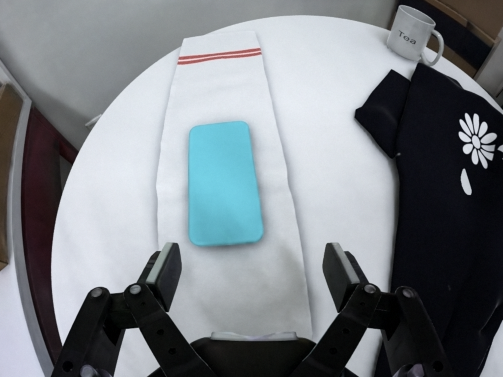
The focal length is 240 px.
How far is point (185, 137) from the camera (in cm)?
27.4
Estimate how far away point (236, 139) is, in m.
0.258
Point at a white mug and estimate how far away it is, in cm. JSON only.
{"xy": [413, 21], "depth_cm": 29.0}
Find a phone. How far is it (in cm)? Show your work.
Pixel: (232, 202)
Endpoints: (188, 186), (256, 181)
Size in the image = √((256 - 188)² + (186 - 181)²) = 68 px
Real size ≈ 6.9 cm
Depth = focal length × real size / size in the image = 240 × 6.9 / 68 = 24.4 cm
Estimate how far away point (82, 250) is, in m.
0.223
